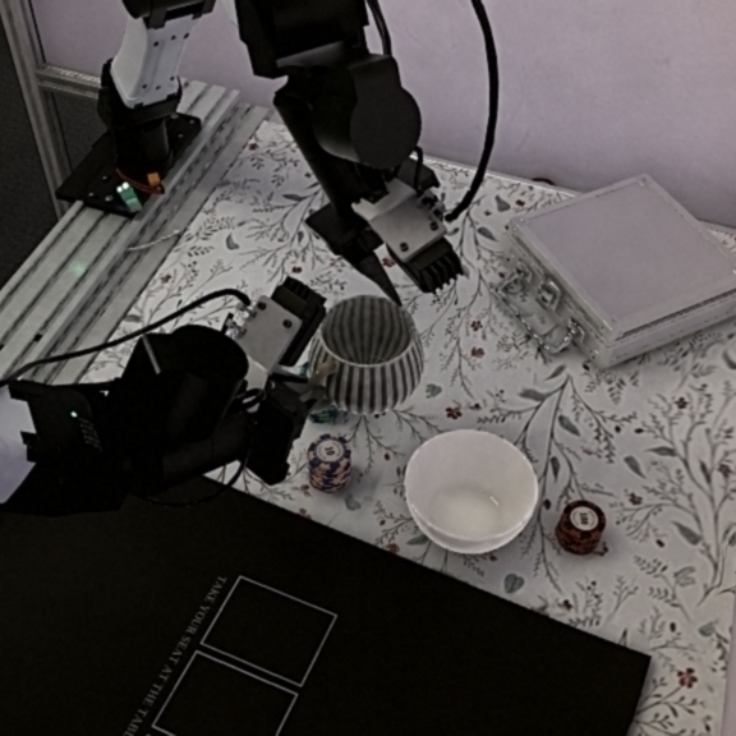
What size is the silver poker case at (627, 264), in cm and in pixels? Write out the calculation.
Real span ~ 24.8 cm
Edges: (511, 312), (709, 231)
Span in pixels = sqrt((709 - 511)**2 + (312 - 231)**2) = 214 px
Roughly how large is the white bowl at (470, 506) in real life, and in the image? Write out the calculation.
Real span ~ 12.1 cm
Edges: (405, 491), (537, 491)
Span in pixels = 537 - 405 = 132 px
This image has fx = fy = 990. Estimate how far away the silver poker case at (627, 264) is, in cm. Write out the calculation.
Distance from the camera = focal length * real span / span in pixels = 990 * 24.8 / 214 = 114.7 cm
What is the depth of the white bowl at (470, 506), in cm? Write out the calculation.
Distance from the camera = focal length * real span / span in pixels = 990 * 12.1 / 132 = 90.8 cm
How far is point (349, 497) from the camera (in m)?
0.955
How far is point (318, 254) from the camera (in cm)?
117.7
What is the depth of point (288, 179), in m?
1.267
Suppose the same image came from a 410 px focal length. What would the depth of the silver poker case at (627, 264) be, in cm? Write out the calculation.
Distance from the camera = focal length * real span / span in pixels = 410 * 24.8 / 214 = 47.5 cm
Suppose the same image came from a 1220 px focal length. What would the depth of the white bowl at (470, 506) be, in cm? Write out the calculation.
Distance from the camera = focal length * real span / span in pixels = 1220 * 12.1 / 132 = 111.8 cm
